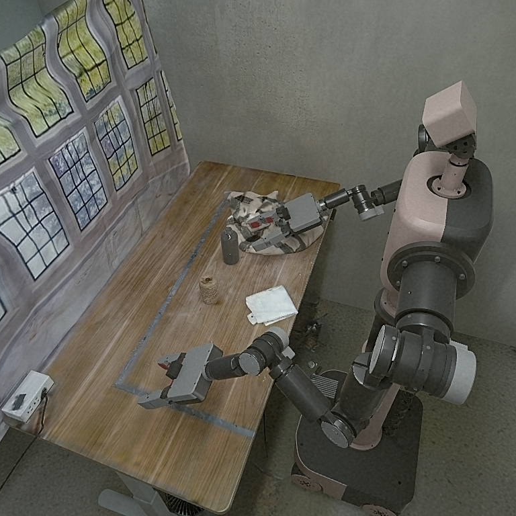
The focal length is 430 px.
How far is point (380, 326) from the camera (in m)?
1.250
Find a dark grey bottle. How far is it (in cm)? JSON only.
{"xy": [226, 239], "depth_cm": 160.0}
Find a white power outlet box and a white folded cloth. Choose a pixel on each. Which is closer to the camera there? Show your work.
White power outlet box: at (24, 404), depth: about 127.3 cm
White folded cloth: at (261, 306), depth: about 152.9 cm
Comparison: 127.3 < 152.9
Closer to the camera: white power outlet box
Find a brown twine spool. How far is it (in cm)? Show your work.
Pixel: (209, 294)
Opposite edges: (206, 274), (212, 305)
Size in the image = sqrt((212 - 206)^2 + (305 - 274)^2) = 32 px
Actual size: about 12.0 cm
Depth = focal length * actual size / size in the image = 430 * 12.0 / 32 = 161.2 cm
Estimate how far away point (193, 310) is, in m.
1.551
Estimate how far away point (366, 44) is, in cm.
158.4
